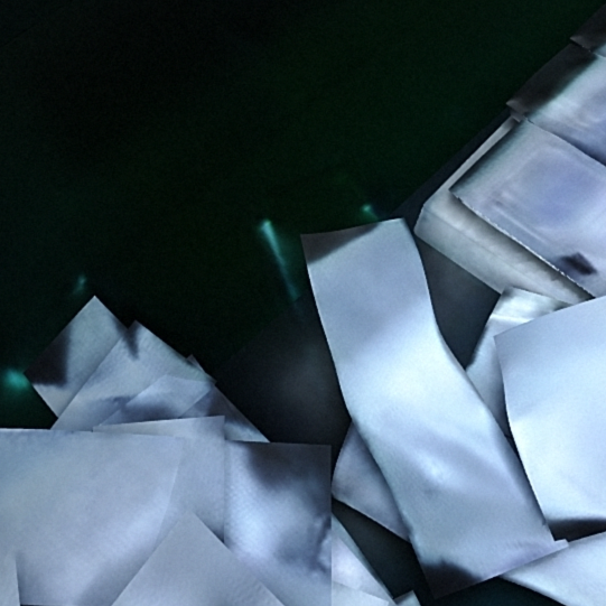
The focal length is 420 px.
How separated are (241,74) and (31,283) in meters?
0.223

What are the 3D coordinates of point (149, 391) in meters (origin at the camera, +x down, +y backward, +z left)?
(0.044, -0.209, 0.076)

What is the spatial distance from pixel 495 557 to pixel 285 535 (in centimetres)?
8.6

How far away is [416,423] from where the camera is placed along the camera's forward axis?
197 millimetres

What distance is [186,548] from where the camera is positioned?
137 millimetres

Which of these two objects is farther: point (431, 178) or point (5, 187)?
point (5, 187)

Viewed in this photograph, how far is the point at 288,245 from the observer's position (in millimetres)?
269

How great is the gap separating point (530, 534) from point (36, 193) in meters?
0.368

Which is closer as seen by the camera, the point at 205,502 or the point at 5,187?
the point at 205,502

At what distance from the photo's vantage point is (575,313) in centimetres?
18.4

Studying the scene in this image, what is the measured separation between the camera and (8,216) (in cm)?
30.7

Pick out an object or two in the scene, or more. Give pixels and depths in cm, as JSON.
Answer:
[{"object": "loose white sleeve", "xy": [389, 338], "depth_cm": 21.8}]

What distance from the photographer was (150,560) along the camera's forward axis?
137mm

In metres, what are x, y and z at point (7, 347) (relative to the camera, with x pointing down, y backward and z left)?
(0.029, -0.267, 0.190)

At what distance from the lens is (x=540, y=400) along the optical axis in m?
0.181

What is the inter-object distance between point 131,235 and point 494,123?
255mm

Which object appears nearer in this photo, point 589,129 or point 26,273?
point 589,129

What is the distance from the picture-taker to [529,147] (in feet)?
0.710
